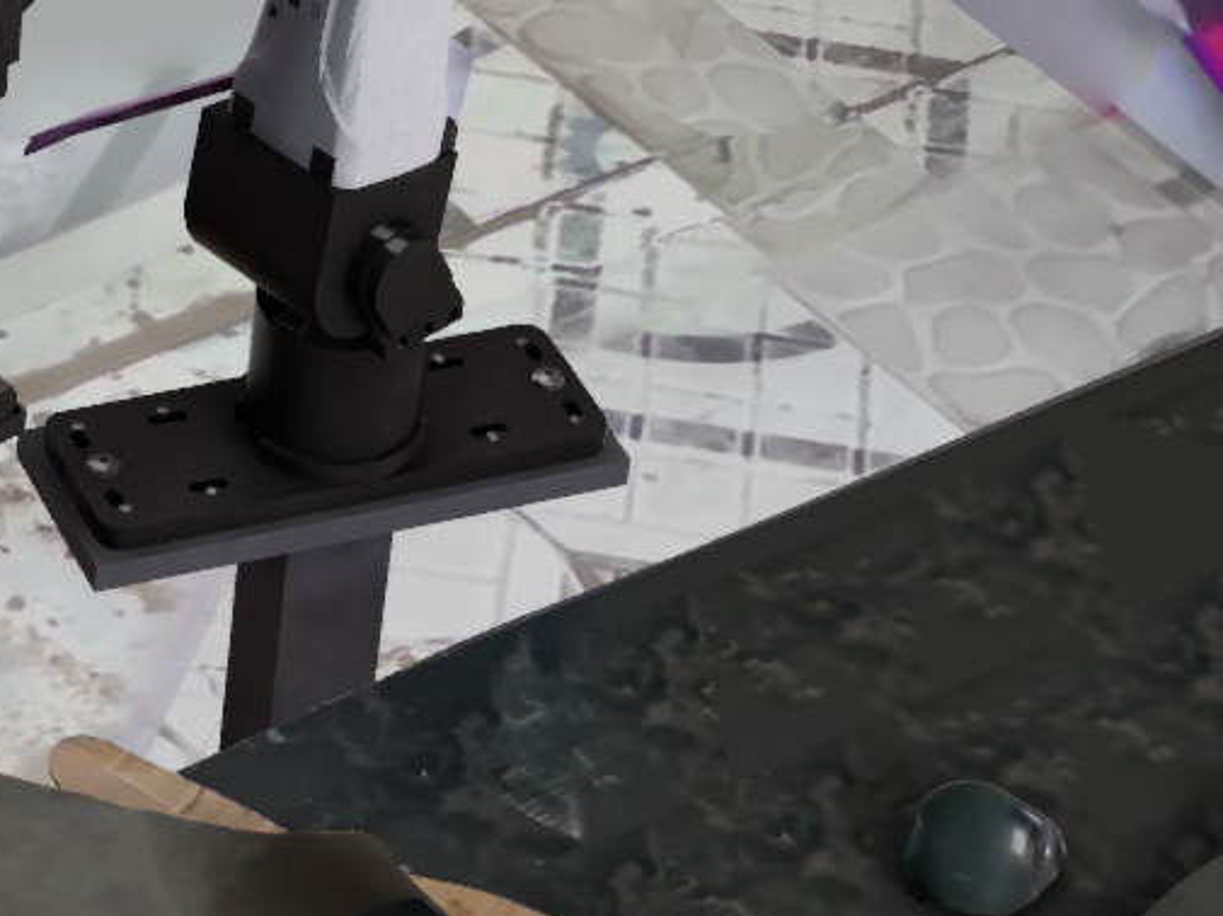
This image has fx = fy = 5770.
- camera range to the dark rounded dome: 6.5 ft
- the dark rounded dome aperture needed: 0.2 ft
